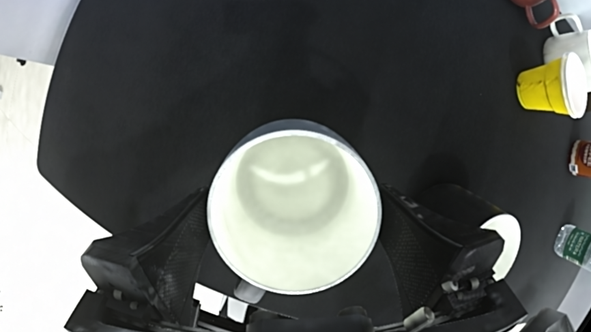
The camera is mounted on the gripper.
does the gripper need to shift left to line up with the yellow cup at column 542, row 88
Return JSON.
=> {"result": false}
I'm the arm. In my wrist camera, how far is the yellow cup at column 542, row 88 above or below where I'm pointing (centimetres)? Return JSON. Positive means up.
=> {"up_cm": 6.8}
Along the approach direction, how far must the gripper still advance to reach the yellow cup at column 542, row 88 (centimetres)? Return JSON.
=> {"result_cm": 6.6}
